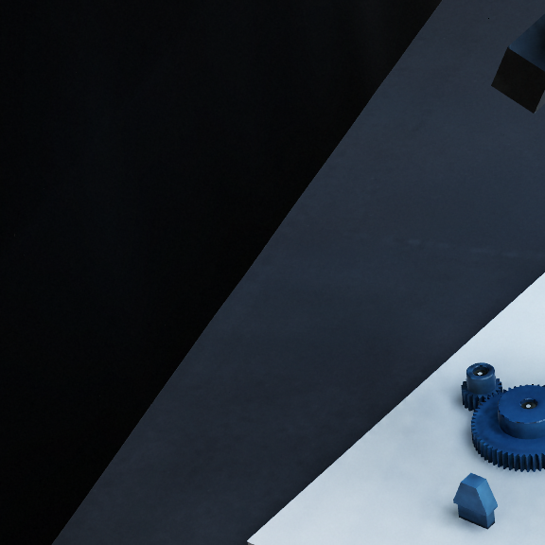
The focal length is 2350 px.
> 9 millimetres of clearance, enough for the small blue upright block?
no
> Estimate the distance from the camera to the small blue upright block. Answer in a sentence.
The camera is separated from the small blue upright block by 1165 millimetres.
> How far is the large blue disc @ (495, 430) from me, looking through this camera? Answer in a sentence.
The distance from the camera to the large blue disc @ (495, 430) is 1224 millimetres.
